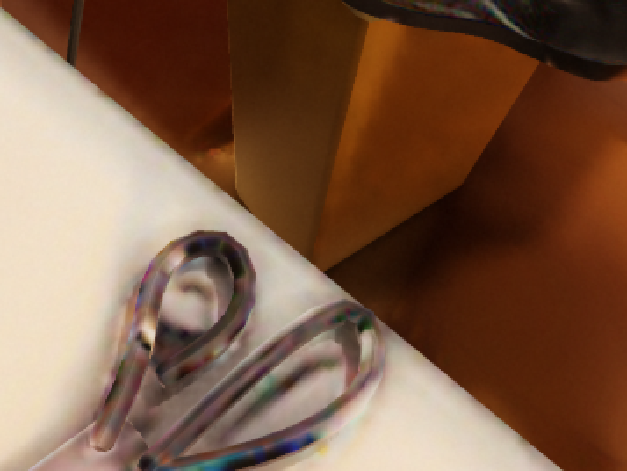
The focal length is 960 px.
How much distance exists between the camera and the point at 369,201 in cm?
108.3

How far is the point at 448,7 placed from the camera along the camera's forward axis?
662 mm

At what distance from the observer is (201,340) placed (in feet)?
1.029

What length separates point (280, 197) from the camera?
3.634ft

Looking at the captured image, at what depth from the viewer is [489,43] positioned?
0.897 meters

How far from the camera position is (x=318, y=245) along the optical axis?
1112 millimetres

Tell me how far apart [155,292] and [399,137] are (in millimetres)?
669

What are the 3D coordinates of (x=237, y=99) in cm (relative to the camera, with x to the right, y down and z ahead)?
(-8.3, -14.9, 104.5)

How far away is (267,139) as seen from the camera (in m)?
1.033

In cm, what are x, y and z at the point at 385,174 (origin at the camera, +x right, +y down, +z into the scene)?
(7.7, -6.5, 103.7)

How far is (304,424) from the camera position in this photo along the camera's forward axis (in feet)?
1.000

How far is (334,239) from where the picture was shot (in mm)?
1125

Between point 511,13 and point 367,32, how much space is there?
0.378ft

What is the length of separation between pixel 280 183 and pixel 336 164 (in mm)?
165

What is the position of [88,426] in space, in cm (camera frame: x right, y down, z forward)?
(-7.1, 6.0, 30.1)

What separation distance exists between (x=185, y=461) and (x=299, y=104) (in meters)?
0.640
